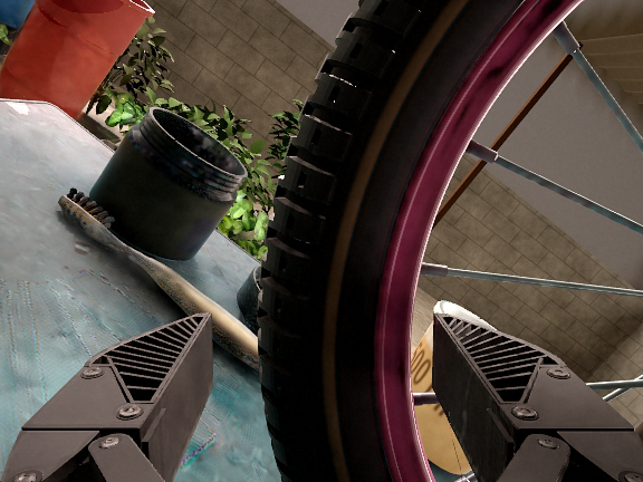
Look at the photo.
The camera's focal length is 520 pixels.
How far into the scene is the pink rimmed bicycle wheel at (378, 209), counting from the camera? Answer in cm.
15.8 centimetres from the camera.
How far into the scene is the dark green jar at (162, 171), counting from the camera? Answer in cm.
33.5 centimetres from the camera.
How far into the scene is the beige toothbrush at (242, 345), counting from the camera? Answer in cm.
31.8 centimetres from the camera.
How far into the scene is pixel (319, 82), counting from the camera? Answer in cm.
16.0 centimetres from the camera.
How far into the scene is pixel (126, 269), counting from the camera? Answer in cm.
32.6 centimetres from the camera.
How far into the scene is pixel (269, 469), counting from the camera? Answer in cm.
26.1 centimetres from the camera.
